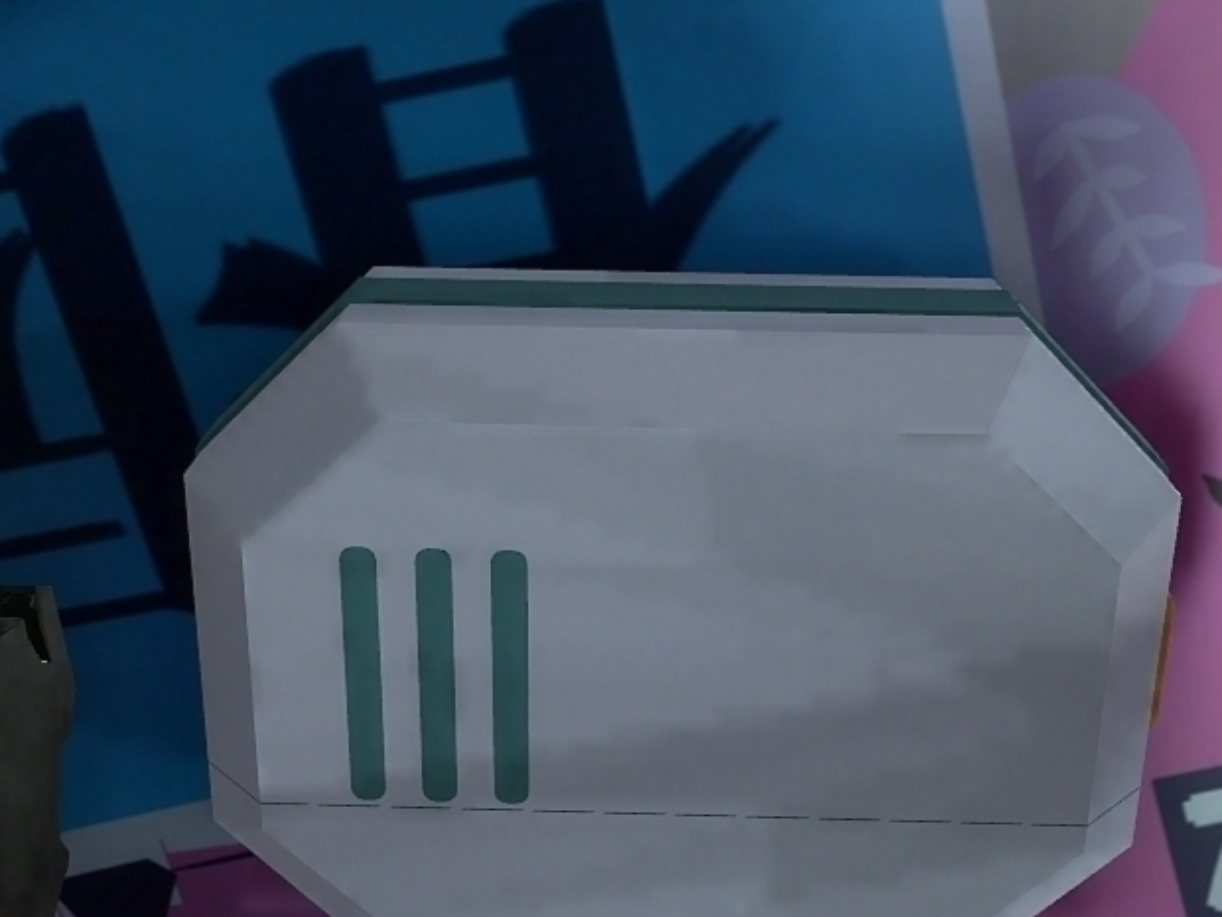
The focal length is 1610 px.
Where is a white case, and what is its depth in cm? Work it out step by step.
Position in the image: (608, 695)
Edge pixels: (195, 603), (1170, 626)
Span in the image = sqrt((1170 - 195)**2 + (626 - 603)**2) = 975 px
Actual span ~ 6.0 cm
Depth = focal length * actual span / span in the image = 1610 * 6.0 / 975 = 9.9 cm
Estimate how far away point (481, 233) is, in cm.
11.1
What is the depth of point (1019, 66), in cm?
10.5
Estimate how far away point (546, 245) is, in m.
0.111
